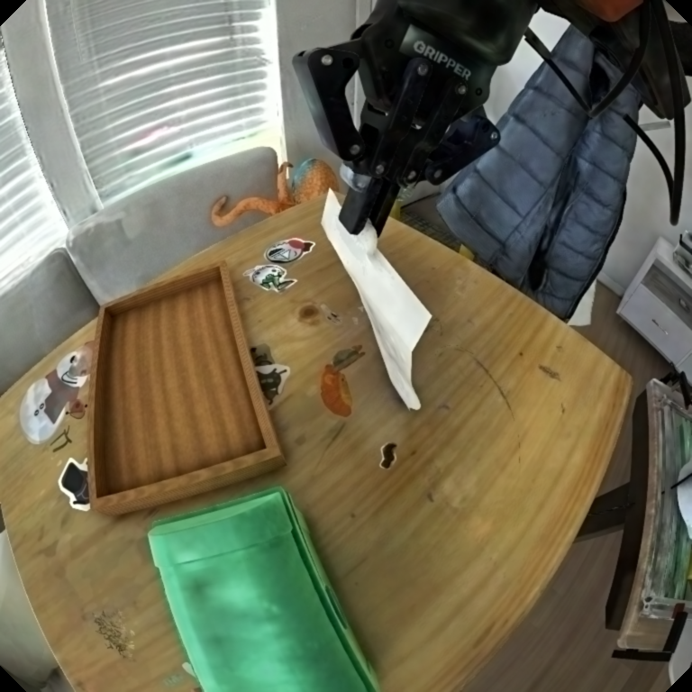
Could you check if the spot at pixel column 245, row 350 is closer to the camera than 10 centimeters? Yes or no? no
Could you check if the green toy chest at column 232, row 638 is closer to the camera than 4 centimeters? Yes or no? no
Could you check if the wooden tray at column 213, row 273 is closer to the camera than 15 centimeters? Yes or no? no
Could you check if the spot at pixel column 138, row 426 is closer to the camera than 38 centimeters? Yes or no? yes
